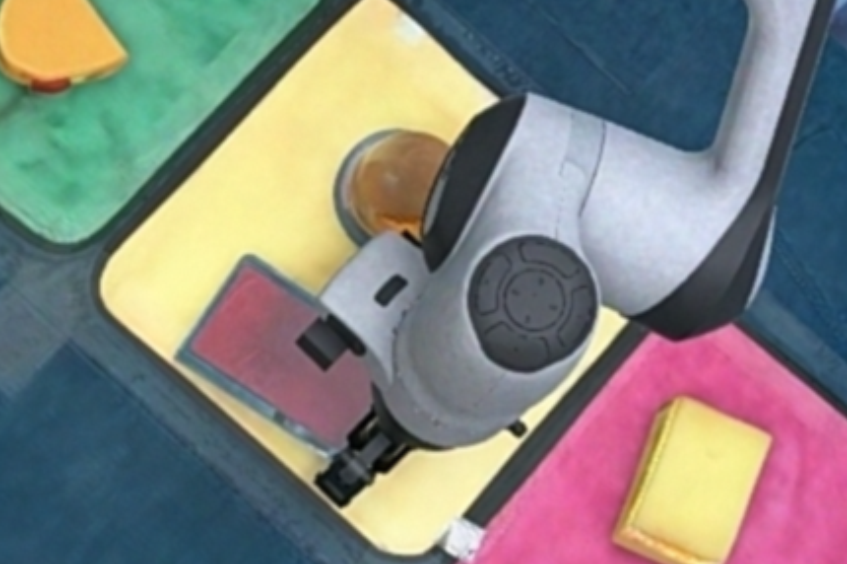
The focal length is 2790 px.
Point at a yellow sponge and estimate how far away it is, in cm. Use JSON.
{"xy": [666, 492], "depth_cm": 176.9}
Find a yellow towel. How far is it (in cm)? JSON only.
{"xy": [296, 109], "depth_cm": 183.4}
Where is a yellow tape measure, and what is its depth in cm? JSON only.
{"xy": [44, 30], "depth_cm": 179.3}
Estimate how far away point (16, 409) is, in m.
1.762
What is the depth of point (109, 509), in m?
1.754
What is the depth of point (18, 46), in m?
1.788
